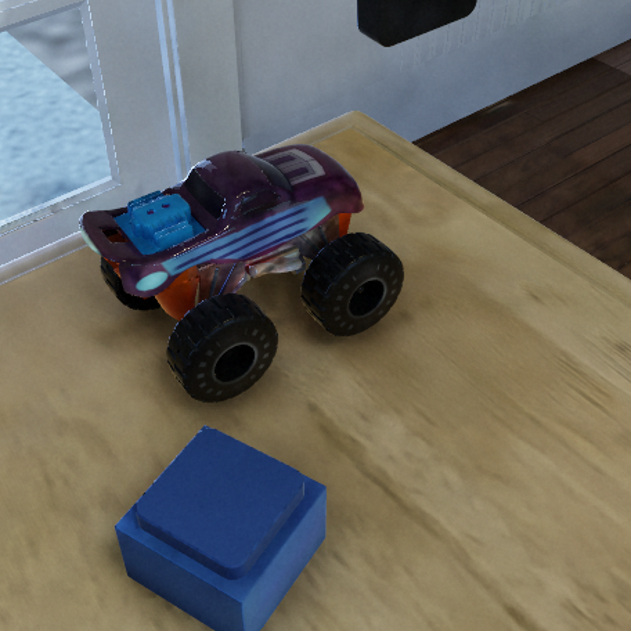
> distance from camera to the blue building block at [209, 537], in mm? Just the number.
179
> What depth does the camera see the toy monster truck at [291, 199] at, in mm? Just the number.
227
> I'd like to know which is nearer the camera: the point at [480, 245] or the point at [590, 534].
point at [590, 534]
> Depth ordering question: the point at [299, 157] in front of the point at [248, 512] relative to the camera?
No
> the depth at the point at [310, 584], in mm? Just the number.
199
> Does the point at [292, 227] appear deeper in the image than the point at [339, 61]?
No
